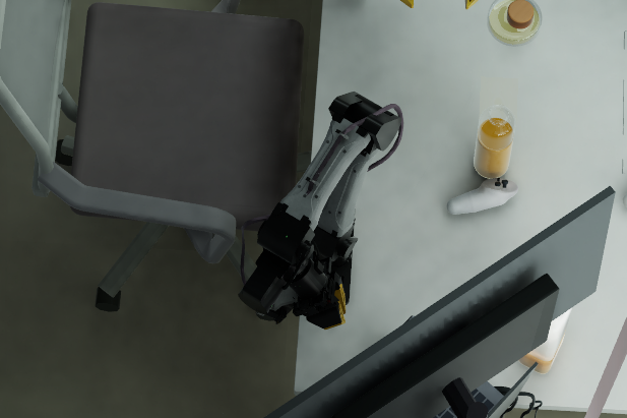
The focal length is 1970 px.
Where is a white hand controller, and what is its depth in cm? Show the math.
Location: (503, 190)
Endpoints: (447, 205), (518, 185)
Size in pixels = sqrt((518 - 447)**2 + (205 - 185)**2) = 74 px
Physical size ~ 13.4 cm
Depth = focal length * physical size / size in pixels = 1970 * 13.4 / 74 = 356.7 cm
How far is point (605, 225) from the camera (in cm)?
284.2
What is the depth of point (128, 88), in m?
3.95
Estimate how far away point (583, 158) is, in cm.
362.5
